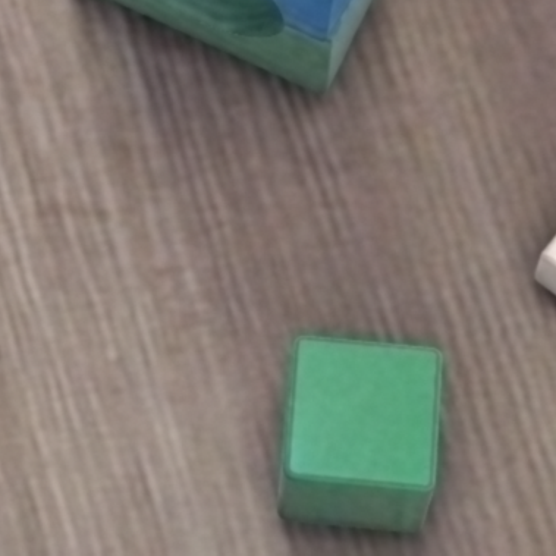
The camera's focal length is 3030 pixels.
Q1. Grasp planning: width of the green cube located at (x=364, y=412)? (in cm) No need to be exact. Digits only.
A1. 3

